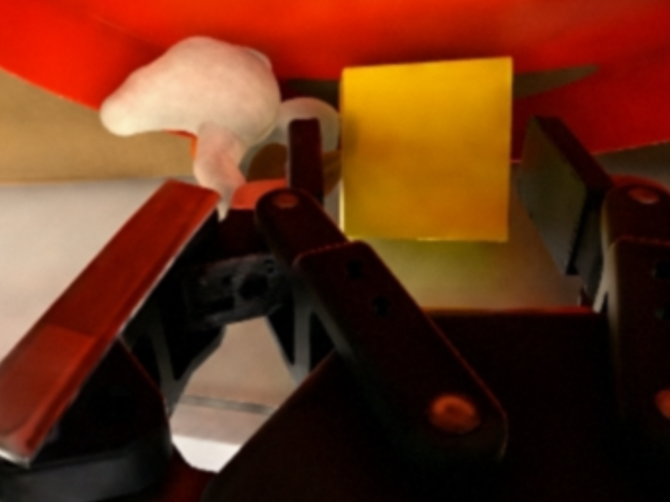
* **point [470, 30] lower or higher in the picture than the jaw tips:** higher
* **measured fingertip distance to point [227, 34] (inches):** 2.2
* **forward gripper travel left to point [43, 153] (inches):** 2.5
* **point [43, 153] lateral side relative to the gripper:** left
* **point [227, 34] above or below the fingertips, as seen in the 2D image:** above
